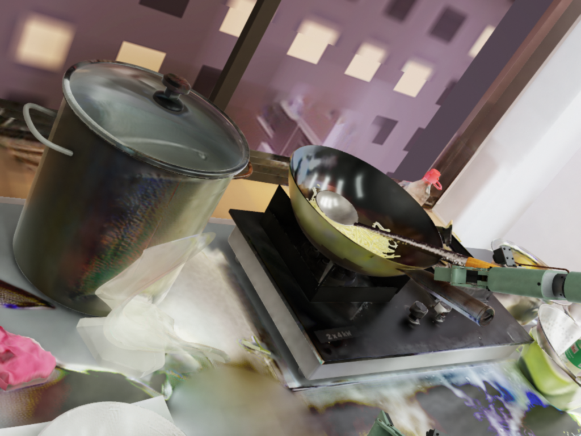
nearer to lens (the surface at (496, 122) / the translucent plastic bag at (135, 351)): translucent plastic bag at (135, 351)
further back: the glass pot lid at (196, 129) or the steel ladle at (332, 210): steel ladle
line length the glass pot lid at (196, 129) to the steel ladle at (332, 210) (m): 0.47
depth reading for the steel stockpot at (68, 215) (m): 0.94
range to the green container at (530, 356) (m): 1.60
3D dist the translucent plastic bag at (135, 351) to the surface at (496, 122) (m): 1.61
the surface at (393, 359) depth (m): 1.26
